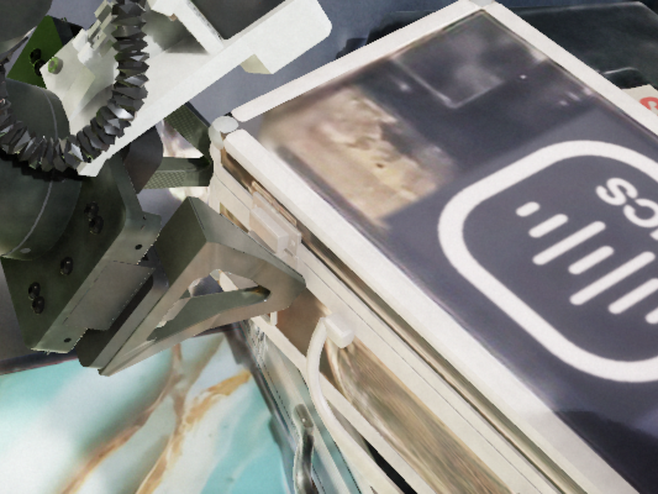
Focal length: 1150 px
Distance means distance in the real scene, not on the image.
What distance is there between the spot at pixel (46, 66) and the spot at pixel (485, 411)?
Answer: 18.3cm or so.
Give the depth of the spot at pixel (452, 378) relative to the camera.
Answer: Around 37.7cm.
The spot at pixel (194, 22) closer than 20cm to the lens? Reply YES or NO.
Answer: NO
